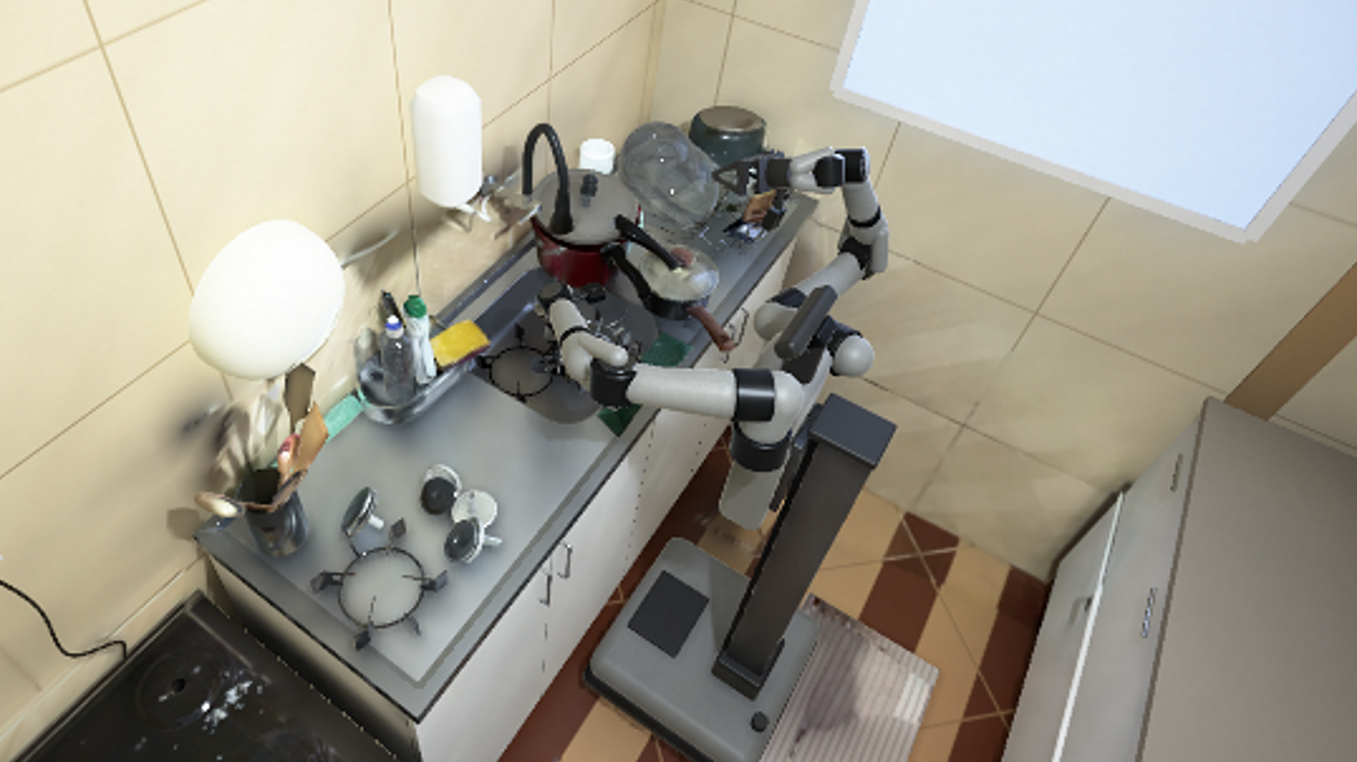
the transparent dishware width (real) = 19 centimeters
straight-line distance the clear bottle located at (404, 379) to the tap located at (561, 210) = 45 centimeters
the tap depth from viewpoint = 171 centimeters
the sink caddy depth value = 172 centimeters
